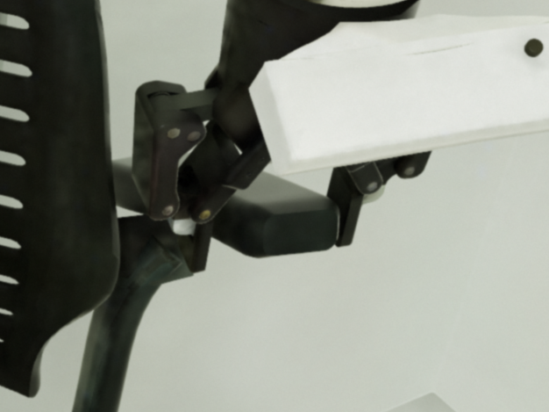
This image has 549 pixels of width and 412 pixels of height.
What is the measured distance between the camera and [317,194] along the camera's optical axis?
0.666 metres

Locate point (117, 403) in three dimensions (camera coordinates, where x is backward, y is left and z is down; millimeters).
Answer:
(-898, 101, 127)

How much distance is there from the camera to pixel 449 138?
50.3cm

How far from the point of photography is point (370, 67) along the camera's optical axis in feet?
1.632

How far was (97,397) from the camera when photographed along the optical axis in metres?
0.886

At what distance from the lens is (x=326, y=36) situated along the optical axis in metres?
0.509

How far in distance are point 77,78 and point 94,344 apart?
0.614 ft

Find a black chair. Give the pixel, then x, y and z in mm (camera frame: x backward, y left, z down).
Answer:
(63,242), at (-779, 117, 21)

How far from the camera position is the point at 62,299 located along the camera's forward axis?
31.28 inches

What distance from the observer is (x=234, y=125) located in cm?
59.1

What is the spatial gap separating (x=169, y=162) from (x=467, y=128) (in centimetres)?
14.2

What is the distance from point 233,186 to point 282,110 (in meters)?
0.132

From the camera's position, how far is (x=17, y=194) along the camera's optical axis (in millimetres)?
778

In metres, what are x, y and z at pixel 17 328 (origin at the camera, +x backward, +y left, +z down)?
(-0.823, 0.151, 0.072)
